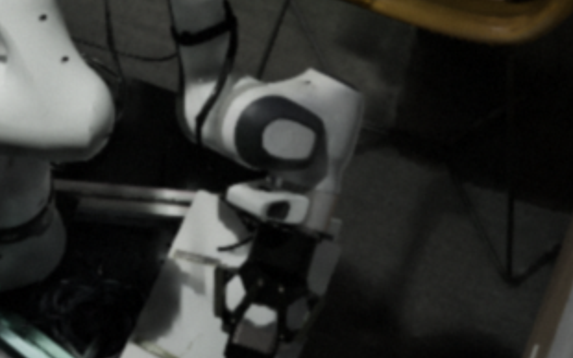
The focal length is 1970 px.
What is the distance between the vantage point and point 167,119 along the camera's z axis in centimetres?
263.3

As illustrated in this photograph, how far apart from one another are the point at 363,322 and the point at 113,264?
1054 millimetres

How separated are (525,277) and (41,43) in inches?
64.73

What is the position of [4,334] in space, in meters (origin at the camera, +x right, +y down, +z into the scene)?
(-0.341, 0.189, 2.413)

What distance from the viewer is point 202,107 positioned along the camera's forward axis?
224.5 centimetres

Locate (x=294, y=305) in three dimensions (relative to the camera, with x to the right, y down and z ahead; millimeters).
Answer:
(11, 158, 2462)

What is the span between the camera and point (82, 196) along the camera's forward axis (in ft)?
8.278

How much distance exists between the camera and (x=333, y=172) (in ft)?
7.547

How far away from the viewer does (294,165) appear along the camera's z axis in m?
2.254

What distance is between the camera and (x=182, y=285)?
2.455 meters

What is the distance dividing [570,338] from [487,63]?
1651 millimetres

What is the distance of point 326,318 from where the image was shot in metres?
3.494

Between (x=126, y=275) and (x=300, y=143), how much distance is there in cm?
37.8

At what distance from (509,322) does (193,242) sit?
3.829 feet

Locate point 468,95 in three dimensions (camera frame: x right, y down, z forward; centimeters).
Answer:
(34.6, -16.0, 373.1)

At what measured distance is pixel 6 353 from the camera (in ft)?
8.003

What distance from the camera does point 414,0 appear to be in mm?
2893
